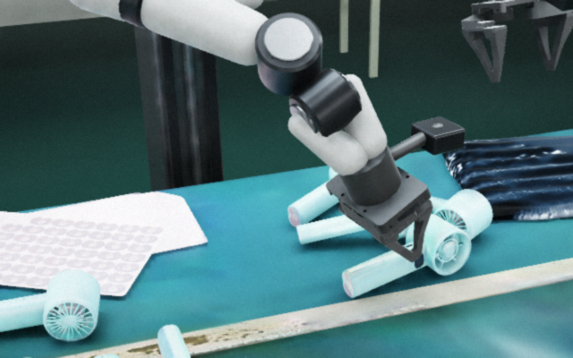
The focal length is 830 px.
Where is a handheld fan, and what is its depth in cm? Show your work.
Position in the image: (389, 267)
Opposite edges: (369, 290), (461, 231)
Apparent size = √((461 - 369)² + (290 - 231)²) = 109 px
Real size ≈ 12.2 cm
Distance = focal length × real size / apparent size = 830 × 12.2 / 109 = 92.9 cm
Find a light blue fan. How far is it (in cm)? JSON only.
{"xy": [75, 316], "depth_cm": 81.8}
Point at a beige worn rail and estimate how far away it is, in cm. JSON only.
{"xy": [543, 277], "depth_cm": 91.7}
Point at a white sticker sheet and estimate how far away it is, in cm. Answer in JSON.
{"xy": [177, 207], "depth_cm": 107.7}
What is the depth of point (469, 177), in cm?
111.4
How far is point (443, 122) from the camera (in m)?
0.870
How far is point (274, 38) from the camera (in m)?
0.776
